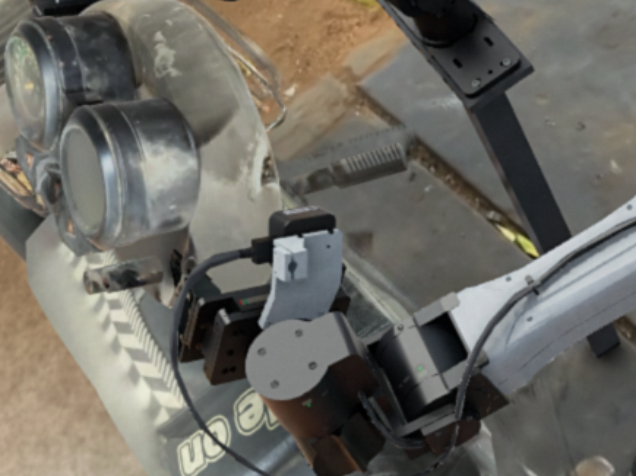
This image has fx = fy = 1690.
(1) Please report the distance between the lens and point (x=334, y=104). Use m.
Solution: Its depth is about 2.83 metres.
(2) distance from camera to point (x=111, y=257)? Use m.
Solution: Around 1.55 metres.
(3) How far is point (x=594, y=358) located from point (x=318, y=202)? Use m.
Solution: roughly 0.55 metres
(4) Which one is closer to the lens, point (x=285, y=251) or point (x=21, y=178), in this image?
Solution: point (x=285, y=251)
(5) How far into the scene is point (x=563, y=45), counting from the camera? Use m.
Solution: Its depth is about 2.72 metres.
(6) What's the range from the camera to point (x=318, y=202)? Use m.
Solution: I'd say 2.74 metres.
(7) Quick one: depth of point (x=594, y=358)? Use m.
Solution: 2.43 metres, roughly.
